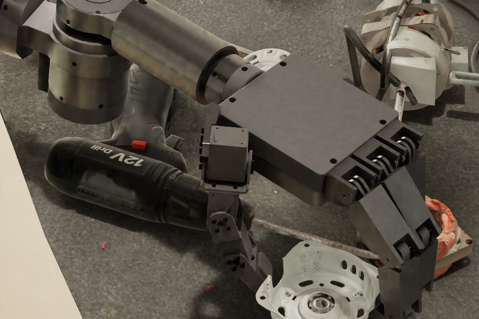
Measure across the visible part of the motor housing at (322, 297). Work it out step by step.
Physical span ≈ 8.3 cm
Edge pixels: (266, 278), (369, 313)
Apparent span = √((369 - 266)² + (313 - 278)²) = 109 px
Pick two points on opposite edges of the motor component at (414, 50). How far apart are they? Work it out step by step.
Physical span ≈ 10.6 cm
Edge pixels: (353, 78), (453, 33)
Apparent span = √((453 - 353)² + (78 - 33)²) = 110 px
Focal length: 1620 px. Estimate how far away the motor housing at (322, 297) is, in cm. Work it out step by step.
Distance = focal length × physical span / apparent span = 1620 × 8.3 / 109 = 123.4 cm
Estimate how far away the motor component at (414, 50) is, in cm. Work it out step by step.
Distance = focal length × physical span / apparent span = 1620 × 10.6 / 110 = 156.1 cm
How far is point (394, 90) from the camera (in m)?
1.454
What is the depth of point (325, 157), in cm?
114.7
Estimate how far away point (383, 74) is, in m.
1.431
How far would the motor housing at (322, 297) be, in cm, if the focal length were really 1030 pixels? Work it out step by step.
Distance = focal length × physical span / apparent span = 1030 × 8.3 / 109 = 78.4 cm
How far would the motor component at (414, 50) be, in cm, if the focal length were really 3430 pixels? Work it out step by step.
Distance = focal length × physical span / apparent span = 3430 × 10.6 / 110 = 330.5 cm
